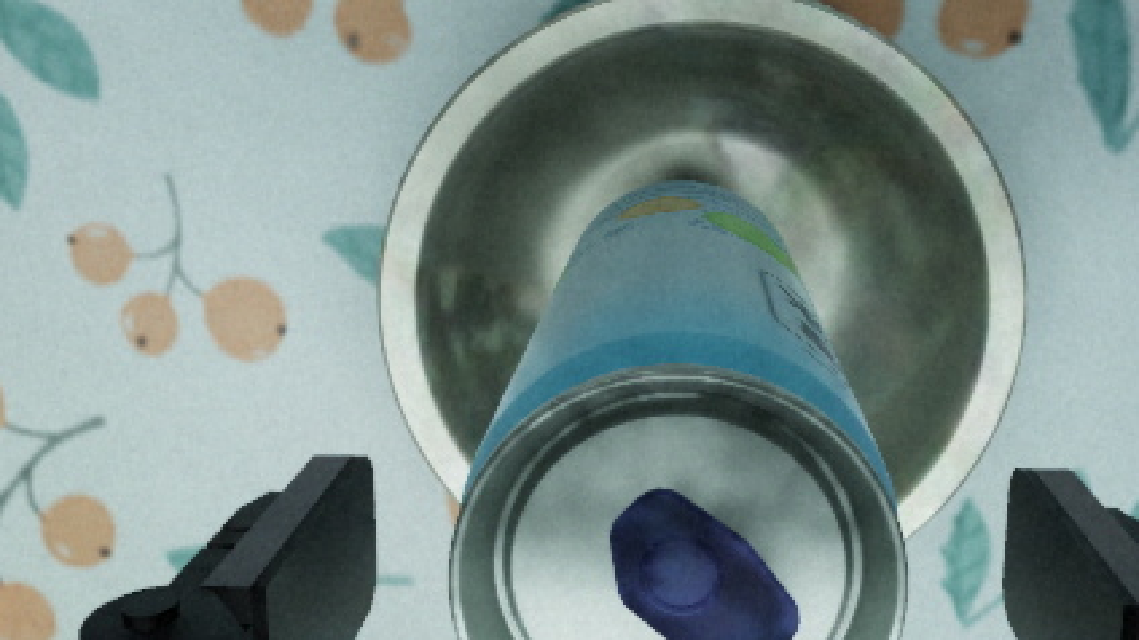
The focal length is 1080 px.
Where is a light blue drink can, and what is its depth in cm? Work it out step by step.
Location: (664, 614)
Opposite edges: (470, 466), (885, 466)
Size in the image = 885 - 470 = 415 px
Actual size ≈ 5.0 cm
Depth = focal length × actual size / size in the image = 1080 × 5.0 / 415 = 13.0 cm
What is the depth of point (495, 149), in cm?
23.8
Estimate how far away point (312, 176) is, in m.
0.267
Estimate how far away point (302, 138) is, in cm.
26.6
